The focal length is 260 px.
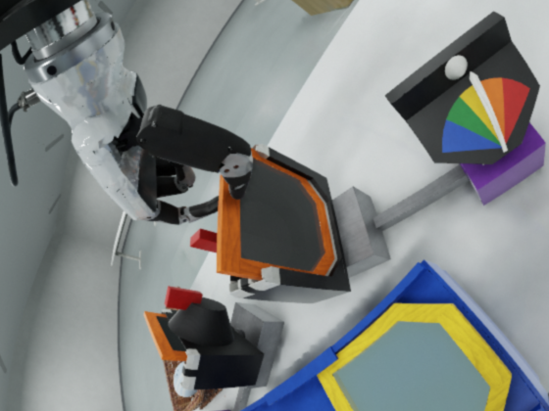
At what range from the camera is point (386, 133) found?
0.307m

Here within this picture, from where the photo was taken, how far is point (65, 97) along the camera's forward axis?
0.272 ft

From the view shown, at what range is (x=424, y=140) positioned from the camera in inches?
6.78

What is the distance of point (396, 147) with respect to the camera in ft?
0.950

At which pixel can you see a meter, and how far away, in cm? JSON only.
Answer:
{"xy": [470, 99], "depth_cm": 14.1}

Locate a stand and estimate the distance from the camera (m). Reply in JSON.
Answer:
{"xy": [286, 285], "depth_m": 0.185}

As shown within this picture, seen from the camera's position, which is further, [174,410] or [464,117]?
[174,410]

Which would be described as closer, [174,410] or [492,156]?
[492,156]

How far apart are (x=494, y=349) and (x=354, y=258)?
16.3 cm

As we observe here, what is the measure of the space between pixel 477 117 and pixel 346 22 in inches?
18.10

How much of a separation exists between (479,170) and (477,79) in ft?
0.243

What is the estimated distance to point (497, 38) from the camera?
0.344 ft

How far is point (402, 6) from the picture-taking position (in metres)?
0.330

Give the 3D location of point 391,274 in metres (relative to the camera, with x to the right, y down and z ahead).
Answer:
(0.125, 0.074, 0.250)

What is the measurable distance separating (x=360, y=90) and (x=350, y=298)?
1.015 feet

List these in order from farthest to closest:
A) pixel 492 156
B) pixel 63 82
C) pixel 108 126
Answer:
1. pixel 492 156
2. pixel 108 126
3. pixel 63 82

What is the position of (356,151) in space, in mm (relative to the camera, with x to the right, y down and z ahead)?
(114, -76, 342)

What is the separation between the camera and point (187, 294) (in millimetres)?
302

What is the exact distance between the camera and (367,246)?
0.242 meters
